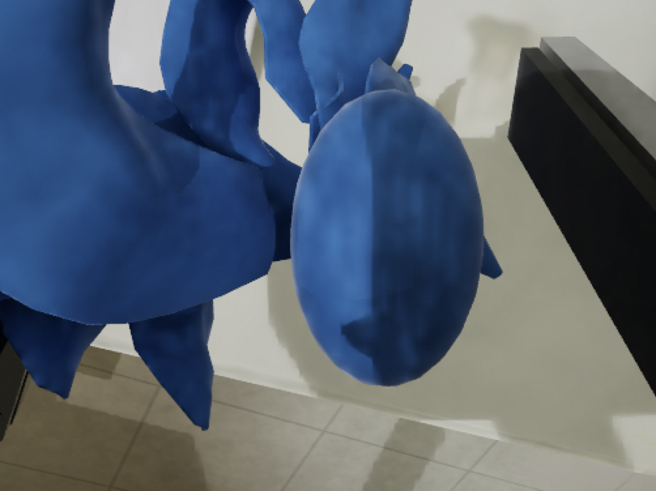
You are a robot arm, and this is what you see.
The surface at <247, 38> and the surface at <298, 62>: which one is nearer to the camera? The surface at <298, 62>.
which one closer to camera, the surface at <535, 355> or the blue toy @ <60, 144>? The blue toy @ <60, 144>.
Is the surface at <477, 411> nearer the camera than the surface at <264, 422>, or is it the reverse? The surface at <477, 411>.
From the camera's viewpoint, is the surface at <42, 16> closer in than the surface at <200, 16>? Yes.
